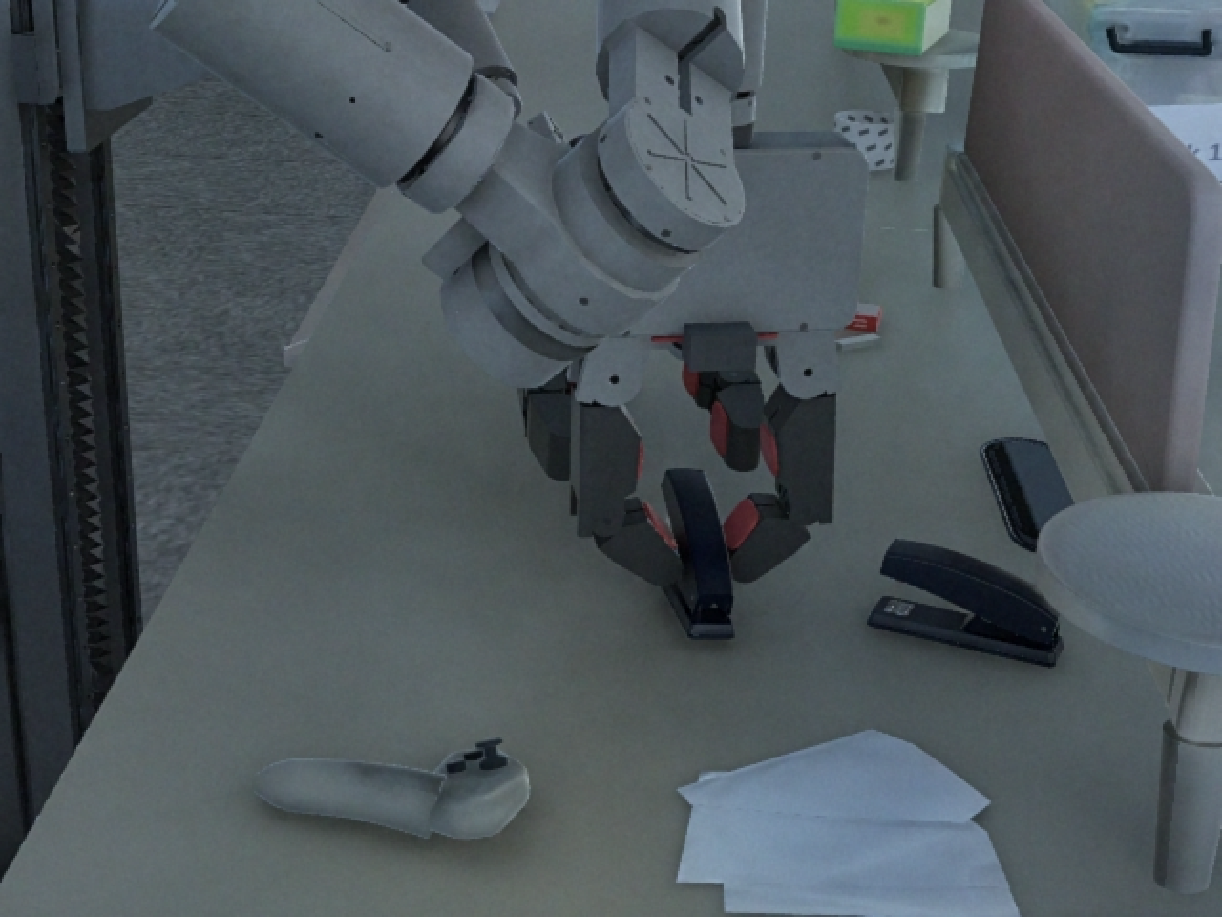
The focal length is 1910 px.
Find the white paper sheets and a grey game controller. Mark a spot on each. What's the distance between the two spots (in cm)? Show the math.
White paper sheets: pixel (760, 820), depth: about 102.0 cm
Grey game controller: pixel (499, 789), depth: about 97.5 cm
Difference in the image plane: about 14.0 cm
Depth difference = 102.0 - 97.5 = 4.5 cm
Straight-line distance = sqrt(difference in the image plane^2 + depth difference^2) = sqrt(14.0^2 + 4.5^2) = 14.7 cm
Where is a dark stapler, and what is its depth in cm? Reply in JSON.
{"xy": [695, 532], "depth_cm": 121.5}
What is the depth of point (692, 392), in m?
1.41
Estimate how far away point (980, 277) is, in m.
1.61
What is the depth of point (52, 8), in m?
1.14
